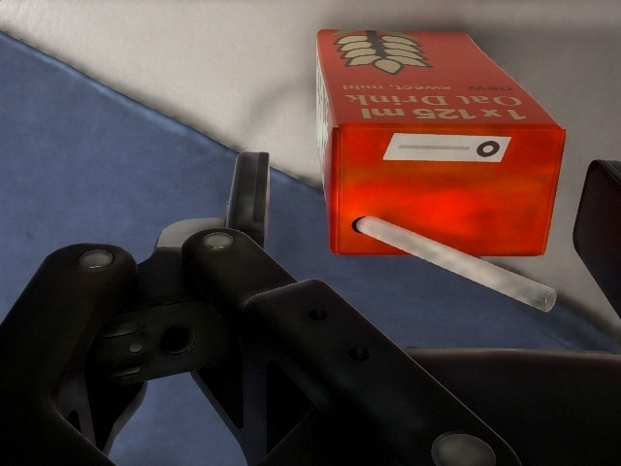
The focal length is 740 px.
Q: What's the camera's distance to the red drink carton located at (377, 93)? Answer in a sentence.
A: I'd say 171 mm.
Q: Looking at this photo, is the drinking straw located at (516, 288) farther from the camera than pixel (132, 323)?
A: yes
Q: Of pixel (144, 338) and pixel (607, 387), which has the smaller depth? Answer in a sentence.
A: Pixel (607, 387) is closest.
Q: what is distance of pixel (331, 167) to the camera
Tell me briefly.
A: Roughly 159 mm.
